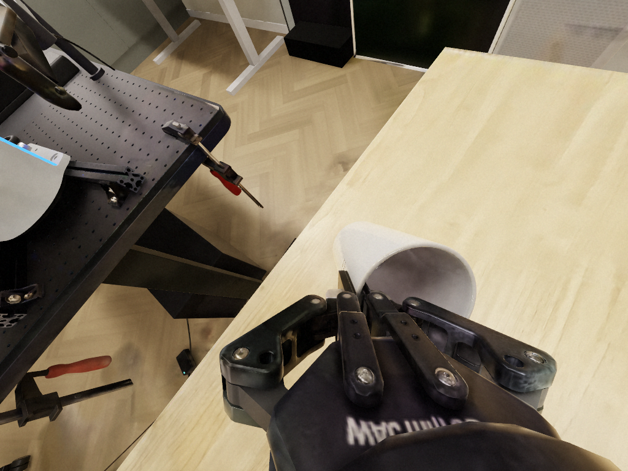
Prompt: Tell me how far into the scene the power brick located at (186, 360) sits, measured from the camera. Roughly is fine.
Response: 39 inches

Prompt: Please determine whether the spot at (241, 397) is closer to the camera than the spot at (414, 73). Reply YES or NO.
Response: YES

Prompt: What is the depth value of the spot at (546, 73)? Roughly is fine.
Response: 13 inches

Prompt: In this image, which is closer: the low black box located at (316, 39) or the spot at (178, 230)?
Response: The spot at (178, 230)

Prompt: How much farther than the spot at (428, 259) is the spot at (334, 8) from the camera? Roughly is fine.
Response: 48 inches

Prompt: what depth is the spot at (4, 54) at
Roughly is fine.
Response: 8 inches

